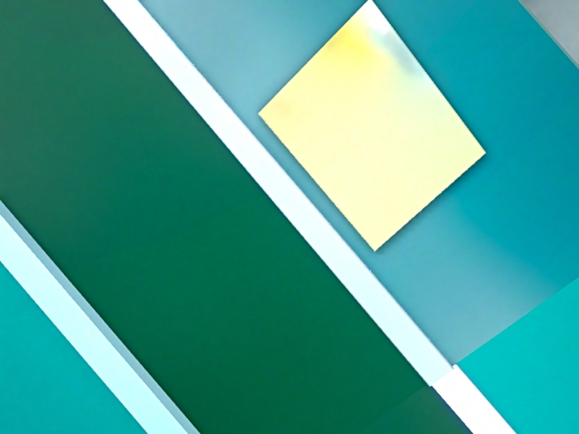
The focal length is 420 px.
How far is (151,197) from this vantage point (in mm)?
713

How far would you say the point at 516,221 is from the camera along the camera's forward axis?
0.630 m

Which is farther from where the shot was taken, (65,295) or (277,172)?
(65,295)

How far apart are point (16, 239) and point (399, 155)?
2.158 feet

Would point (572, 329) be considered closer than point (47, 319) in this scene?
Yes

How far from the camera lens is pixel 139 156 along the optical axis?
2.321 ft

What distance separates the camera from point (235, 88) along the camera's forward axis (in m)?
0.671

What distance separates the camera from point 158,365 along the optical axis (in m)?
0.748

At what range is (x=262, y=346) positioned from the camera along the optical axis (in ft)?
2.343

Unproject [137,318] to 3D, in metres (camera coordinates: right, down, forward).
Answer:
(-0.267, 0.178, 0.744)

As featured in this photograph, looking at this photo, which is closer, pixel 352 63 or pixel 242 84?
pixel 352 63

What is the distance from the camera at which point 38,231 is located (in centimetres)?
75.4

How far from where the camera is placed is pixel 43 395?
0.796 m

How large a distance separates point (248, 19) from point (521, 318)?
0.622 metres

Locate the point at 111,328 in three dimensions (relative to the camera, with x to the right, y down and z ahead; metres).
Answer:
(-0.318, 0.198, 0.754)

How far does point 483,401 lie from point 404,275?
0.230 m

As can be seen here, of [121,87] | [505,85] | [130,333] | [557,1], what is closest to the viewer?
[505,85]

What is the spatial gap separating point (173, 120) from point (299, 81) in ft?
0.709

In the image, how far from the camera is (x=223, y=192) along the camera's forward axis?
692mm

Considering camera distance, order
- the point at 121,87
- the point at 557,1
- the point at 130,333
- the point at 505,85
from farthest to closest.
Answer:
the point at 557,1 > the point at 130,333 > the point at 121,87 > the point at 505,85

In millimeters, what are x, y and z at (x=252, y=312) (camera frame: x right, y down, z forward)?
(-63, 160, 710)

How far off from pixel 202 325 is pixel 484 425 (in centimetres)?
48.0

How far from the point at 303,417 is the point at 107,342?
1.181 ft
